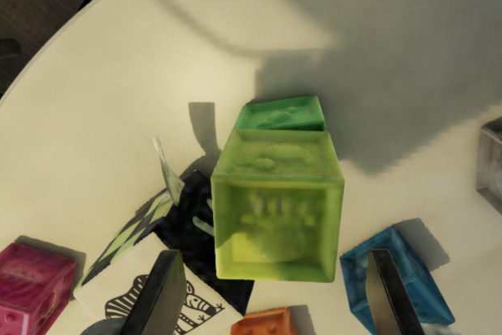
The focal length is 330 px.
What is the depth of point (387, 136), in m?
0.240
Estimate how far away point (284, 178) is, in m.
0.130
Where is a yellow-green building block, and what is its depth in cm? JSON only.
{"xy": [282, 208], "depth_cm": 13.9}
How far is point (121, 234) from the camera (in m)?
0.225
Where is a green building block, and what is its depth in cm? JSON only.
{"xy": [290, 109], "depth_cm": 21.4}
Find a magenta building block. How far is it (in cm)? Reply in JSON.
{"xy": [14, 306], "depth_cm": 23.3}
